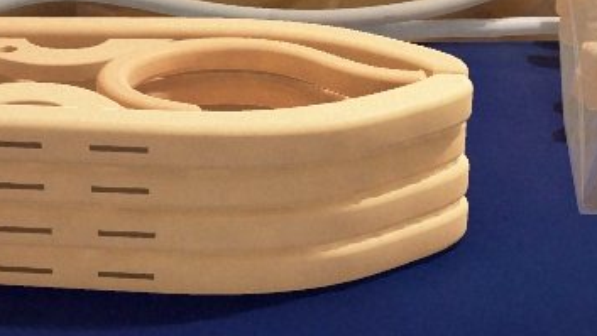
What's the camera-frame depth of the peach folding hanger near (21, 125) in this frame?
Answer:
0.234 meters
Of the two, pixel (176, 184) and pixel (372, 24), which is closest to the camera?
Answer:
pixel (176, 184)
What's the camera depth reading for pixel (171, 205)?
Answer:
0.239 meters
